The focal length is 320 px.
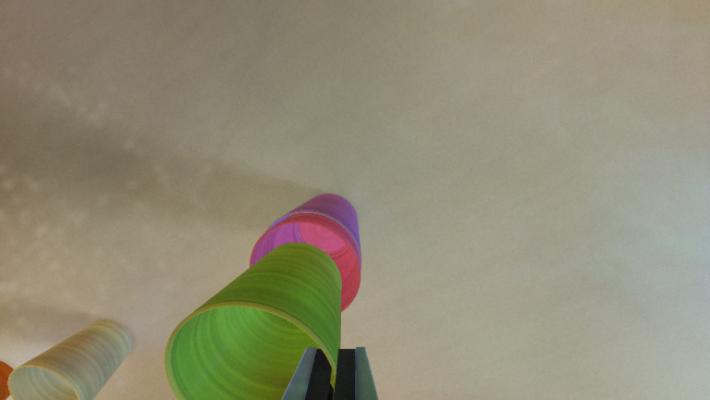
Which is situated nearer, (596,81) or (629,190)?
(596,81)

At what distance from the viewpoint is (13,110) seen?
0.320 m

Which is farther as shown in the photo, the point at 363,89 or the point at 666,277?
the point at 666,277

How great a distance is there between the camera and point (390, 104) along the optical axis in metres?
0.280

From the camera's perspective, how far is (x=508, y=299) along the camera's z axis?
32.4 cm

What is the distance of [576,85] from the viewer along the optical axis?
0.854 feet

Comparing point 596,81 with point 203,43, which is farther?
point 203,43

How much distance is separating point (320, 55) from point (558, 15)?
7.41 inches

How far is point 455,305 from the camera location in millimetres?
332

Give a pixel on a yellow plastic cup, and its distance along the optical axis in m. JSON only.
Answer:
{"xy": [71, 374], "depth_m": 0.314}

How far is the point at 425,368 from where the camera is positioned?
36.0 cm

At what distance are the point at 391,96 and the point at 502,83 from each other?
91mm

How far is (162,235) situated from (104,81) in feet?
0.515

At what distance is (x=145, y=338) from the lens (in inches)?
15.43

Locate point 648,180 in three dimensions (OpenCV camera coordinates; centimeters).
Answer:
(25.1, -1.7, 27.6)

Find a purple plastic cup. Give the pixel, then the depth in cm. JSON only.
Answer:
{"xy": [332, 210], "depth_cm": 24.4}

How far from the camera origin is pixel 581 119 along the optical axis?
26.7 cm

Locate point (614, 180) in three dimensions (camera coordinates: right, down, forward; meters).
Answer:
(0.224, -0.017, 0.279)

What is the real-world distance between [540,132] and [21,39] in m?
0.474
